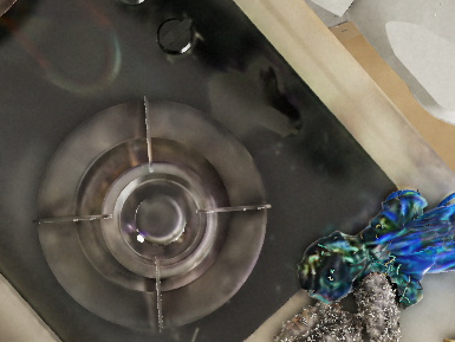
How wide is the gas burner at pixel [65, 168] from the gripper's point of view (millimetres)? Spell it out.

two hundred fifty-one millimetres

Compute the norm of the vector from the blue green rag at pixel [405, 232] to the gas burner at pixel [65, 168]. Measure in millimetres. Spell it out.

three hundred ninety millimetres

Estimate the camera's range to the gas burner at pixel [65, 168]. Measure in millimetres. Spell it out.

one thousand fifteen millimetres

